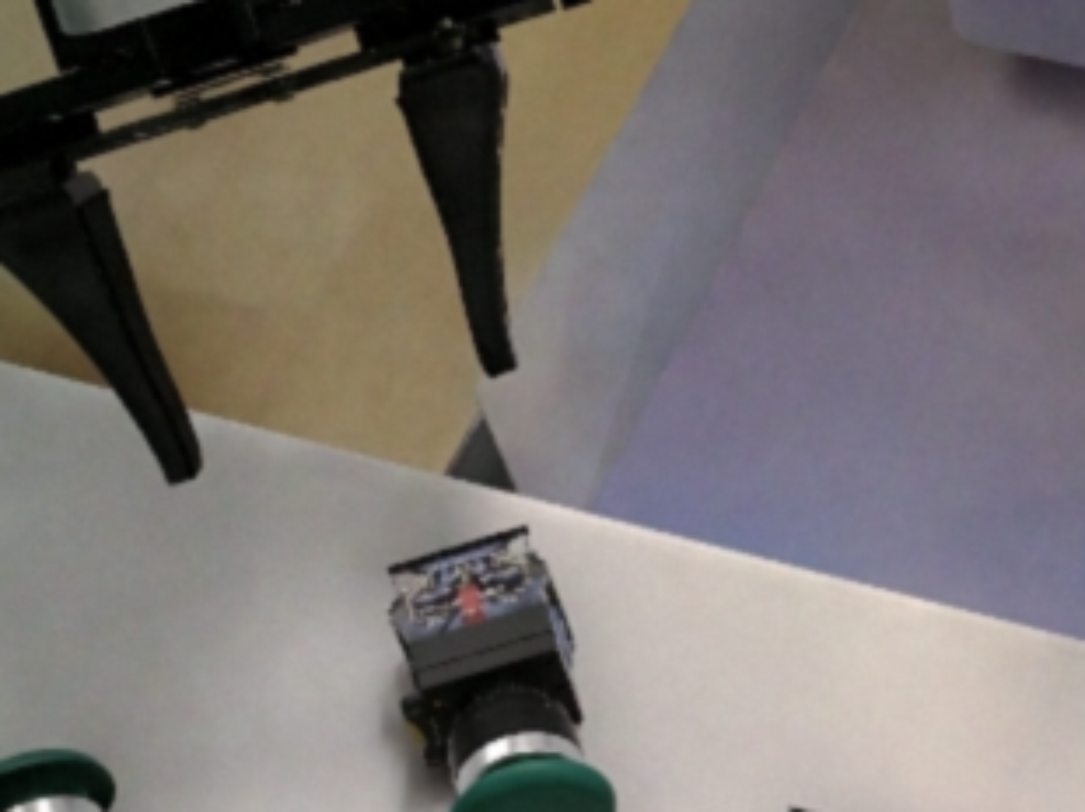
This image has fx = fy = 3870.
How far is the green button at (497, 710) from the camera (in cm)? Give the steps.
True size ≈ 3.9 cm
Edge pixels: (413, 737), (577, 686)
Size in the image = √((577 - 413)² + (737 - 686)²) = 172 px
Distance from the camera = focal length · true size / size in the image = 3870 · 3.9 / 172 = 87.8 cm
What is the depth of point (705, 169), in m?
1.70
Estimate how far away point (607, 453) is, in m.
1.62
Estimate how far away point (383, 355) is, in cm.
189.3
